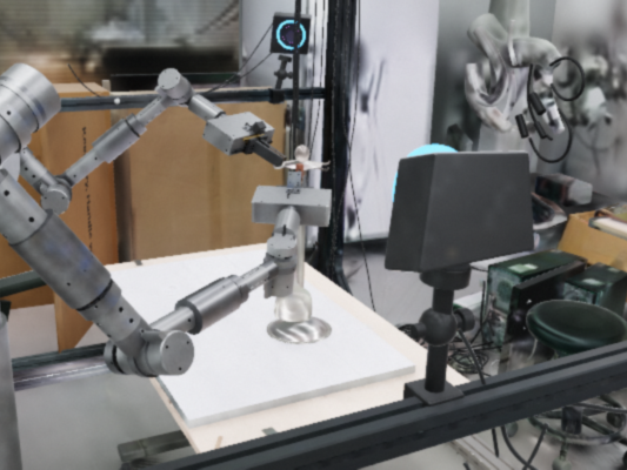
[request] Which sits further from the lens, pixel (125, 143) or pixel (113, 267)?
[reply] pixel (113, 267)
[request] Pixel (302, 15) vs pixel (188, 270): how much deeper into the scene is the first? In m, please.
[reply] 0.71
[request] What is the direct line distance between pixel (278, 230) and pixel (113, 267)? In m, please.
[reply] 0.97
